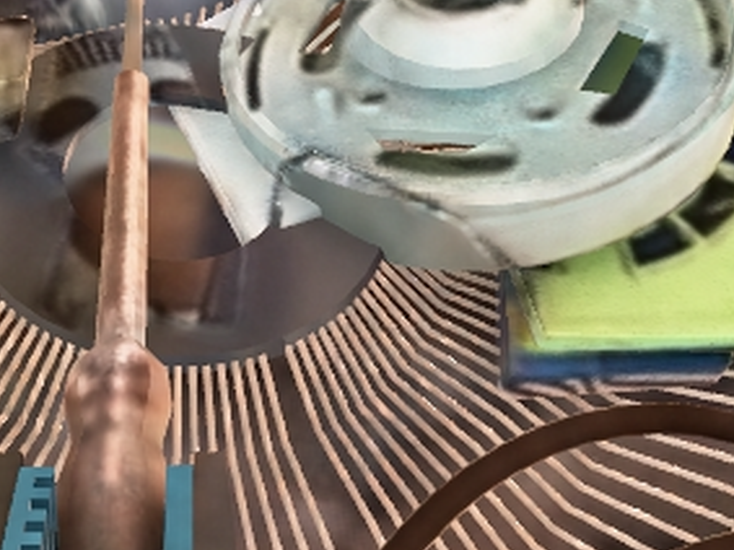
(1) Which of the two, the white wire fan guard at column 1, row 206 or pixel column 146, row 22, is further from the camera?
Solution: Pixel column 146, row 22 is further away.
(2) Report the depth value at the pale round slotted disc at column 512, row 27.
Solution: Its depth is about 26.2 centimetres.
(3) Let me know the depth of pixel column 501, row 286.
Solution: Around 26.3 centimetres.
